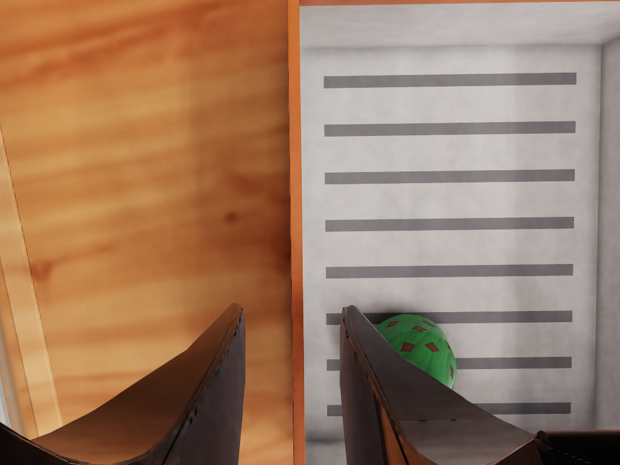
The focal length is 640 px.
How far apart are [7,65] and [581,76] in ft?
0.639

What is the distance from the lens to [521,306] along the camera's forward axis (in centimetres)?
21.8

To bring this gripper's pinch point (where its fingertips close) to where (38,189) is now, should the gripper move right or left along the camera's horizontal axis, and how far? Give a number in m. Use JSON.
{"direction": "left", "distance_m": 0.091}

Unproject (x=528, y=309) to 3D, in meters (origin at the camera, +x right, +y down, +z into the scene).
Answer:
(0.075, 0.026, 0.219)

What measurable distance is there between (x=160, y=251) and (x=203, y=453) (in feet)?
0.448

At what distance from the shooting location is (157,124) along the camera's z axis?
21.9 cm

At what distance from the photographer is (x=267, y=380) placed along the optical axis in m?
0.226

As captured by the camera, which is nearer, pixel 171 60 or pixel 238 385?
pixel 238 385

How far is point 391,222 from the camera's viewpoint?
0.216 metres

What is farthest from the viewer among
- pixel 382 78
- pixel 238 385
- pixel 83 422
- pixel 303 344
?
pixel 382 78

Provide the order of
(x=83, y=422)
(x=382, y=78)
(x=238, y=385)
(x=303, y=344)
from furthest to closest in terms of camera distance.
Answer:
(x=382, y=78) → (x=303, y=344) → (x=238, y=385) → (x=83, y=422)

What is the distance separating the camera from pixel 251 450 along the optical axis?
22.8 cm

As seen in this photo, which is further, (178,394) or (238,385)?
(238,385)

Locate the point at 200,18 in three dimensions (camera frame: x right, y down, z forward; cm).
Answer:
(-3.8, -7.3, 21.7)

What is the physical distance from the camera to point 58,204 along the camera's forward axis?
0.724 feet

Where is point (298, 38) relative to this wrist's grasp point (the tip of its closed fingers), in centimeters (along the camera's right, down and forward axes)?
(0.1, -6.4, 1.0)

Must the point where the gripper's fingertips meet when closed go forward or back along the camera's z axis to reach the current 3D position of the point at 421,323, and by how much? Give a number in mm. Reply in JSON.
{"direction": "forward", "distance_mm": 58}

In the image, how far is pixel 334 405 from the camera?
22.0 cm

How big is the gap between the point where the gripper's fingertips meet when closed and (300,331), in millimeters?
17

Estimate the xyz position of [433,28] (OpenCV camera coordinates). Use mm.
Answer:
(36, -60, 187)

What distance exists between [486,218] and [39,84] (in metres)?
0.160

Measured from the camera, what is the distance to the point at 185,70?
21.8 centimetres

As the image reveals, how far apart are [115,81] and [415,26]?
0.341 ft

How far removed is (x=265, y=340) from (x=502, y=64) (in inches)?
4.89

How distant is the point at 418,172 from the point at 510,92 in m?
0.041

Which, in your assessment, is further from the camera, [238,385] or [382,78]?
[382,78]

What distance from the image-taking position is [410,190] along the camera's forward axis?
21.5 cm
